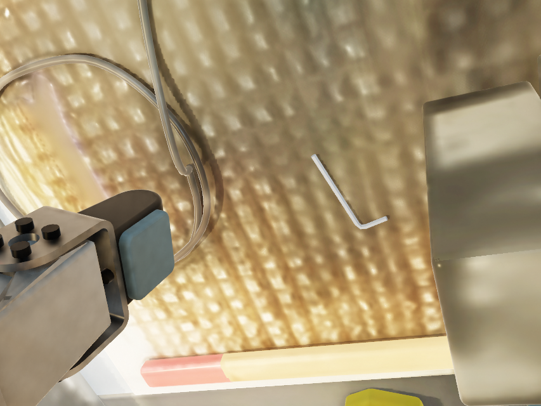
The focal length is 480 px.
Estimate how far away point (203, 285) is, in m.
0.35
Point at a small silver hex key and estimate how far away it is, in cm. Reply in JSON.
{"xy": [371, 224], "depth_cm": 29.3}
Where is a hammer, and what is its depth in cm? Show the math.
Pixel: (297, 367)
Edges: (295, 348), (297, 378)
Size in pixels = sqrt((297 - 295)^2 + (378 - 348)^2) = 30 px
True size ≈ 2.3 cm
Depth = focal length * true size / size in pixels = 480 * 2.3 / 30 = 36.8 cm
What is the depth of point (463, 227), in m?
0.13
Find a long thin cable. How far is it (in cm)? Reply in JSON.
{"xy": [151, 59], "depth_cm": 25.9}
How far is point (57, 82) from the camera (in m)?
0.28
